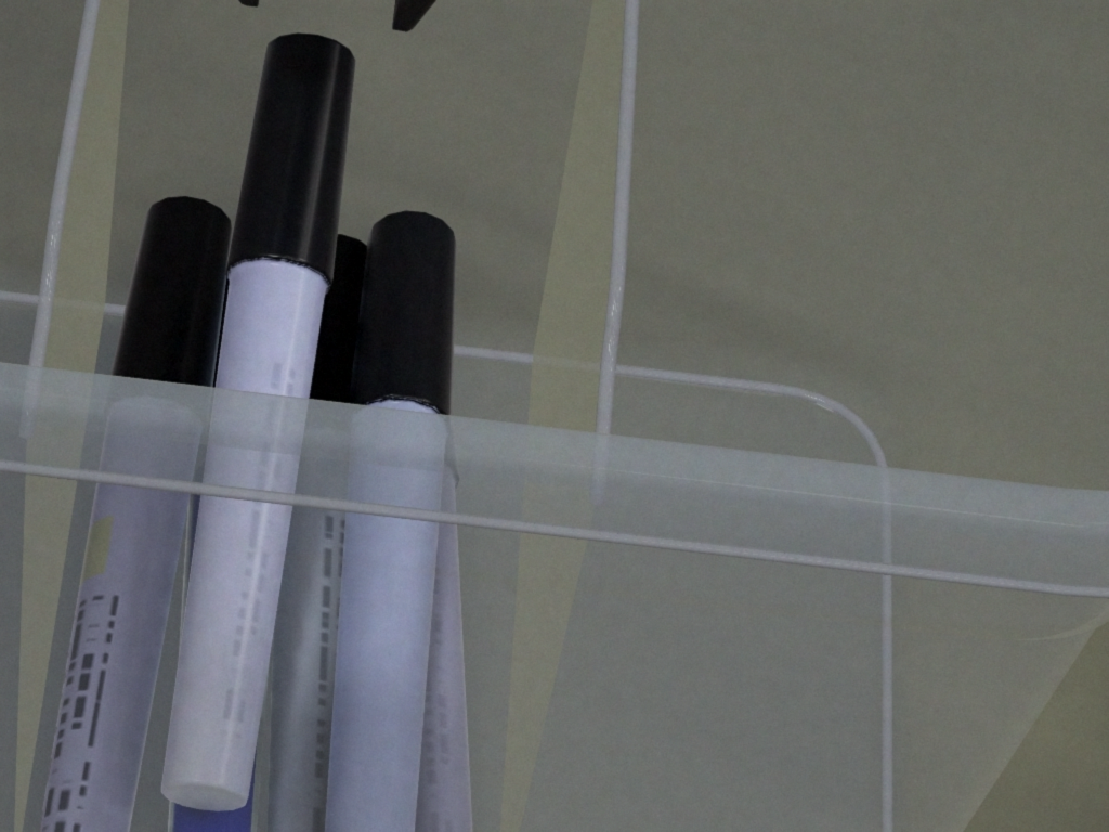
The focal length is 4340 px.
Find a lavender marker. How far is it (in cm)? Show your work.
Pixel: (278, 349)
Endpoints: (224, 321), (318, 332)
Apparent size = sqrt((318 - 224)^2 + (332 - 321)^2) = 95 px
Real size ≈ 1.6 cm
Depth = focal length * real size / apparent size = 4340 * 1.6 / 95 = 73.1 cm
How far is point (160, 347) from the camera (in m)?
0.759
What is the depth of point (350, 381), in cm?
76.7
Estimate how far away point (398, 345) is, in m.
0.759
